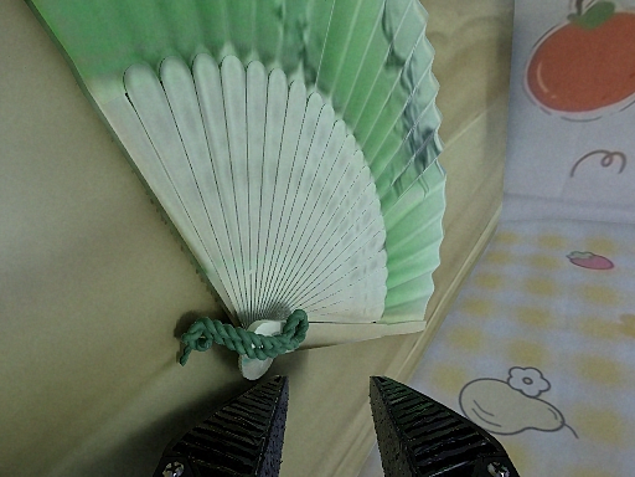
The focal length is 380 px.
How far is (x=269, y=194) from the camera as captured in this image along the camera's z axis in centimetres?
12.5

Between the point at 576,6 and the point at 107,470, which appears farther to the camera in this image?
the point at 576,6

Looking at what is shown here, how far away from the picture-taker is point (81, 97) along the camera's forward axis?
0.273 feet

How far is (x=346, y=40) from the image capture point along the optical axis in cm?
14.8

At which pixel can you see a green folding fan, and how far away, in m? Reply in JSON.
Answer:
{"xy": [257, 188], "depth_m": 0.121}

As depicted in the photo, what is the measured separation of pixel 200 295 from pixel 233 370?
3.4 centimetres

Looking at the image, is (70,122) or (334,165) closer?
(70,122)

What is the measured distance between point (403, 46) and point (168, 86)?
0.139m

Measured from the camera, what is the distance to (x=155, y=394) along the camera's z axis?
109mm

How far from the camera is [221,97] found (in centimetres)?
10.7

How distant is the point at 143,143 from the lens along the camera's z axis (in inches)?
3.61

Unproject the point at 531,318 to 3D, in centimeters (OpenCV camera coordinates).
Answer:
(18.7, 7.0, 32.8)

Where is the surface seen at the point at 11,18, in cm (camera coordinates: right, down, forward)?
(-5.8, -4.2, 7.2)

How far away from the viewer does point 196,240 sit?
0.108 metres

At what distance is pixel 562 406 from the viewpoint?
253mm

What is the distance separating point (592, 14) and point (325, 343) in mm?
414

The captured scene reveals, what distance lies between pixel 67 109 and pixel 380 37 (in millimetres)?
138

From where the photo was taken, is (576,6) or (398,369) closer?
(398,369)
